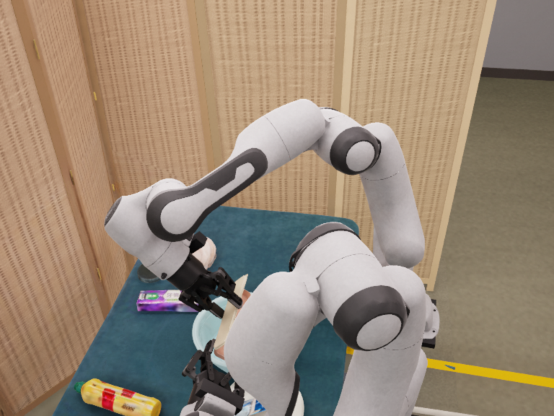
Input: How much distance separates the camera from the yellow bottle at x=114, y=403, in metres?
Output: approx. 1.37 m
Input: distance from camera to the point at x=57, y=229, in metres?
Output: approx. 1.95 m
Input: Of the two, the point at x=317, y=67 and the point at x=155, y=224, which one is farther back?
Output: the point at x=317, y=67
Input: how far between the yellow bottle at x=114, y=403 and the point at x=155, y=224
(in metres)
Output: approx. 0.59 m
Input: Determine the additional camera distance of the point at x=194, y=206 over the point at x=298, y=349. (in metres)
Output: approx. 0.23 m
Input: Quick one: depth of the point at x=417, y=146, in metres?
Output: approx. 2.26 m
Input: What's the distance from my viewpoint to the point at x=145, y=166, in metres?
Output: approx. 2.43 m
